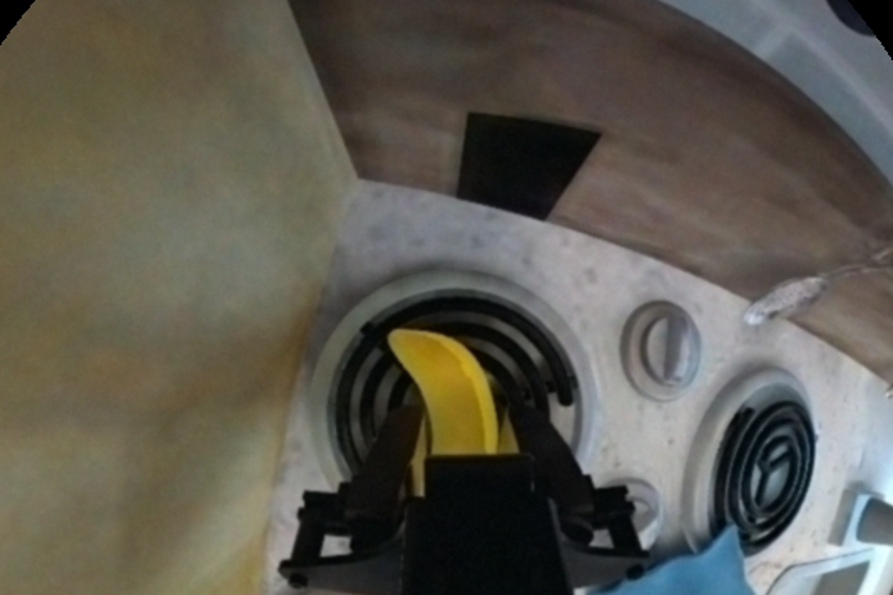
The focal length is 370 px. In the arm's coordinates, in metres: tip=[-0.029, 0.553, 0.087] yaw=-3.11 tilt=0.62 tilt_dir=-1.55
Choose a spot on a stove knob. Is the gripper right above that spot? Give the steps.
Stove knob: at (666, 340)
Spot straight below the gripper: (461, 418)
Gap right in the image ~ 0.104 m
Gap up in the image ~ 0.034 m
Image right, in the arm's axes = (cos(yaw), sin(yaw)) = (cos(-3.11), sin(-3.11)) = (-1.000, -0.032)
Image up, in the arm's axes = (-sin(yaw), cos(yaw)) = (0.032, -1.000)
Move = gap right * image right + gap up * image up = 0.104 * (-1.000, -0.032) + 0.034 * (0.032, -1.000) = (-0.103, -0.037) m
Goal = tip + move = (-0.029, 0.553) + (-0.103, -0.037) = (-0.132, 0.516) m
Length of the move = sqrt((-0.103)**2 + (-0.037)**2) = 0.109 m
Lined up (within 0.02 m)? 0.109 >= 0.02, so no
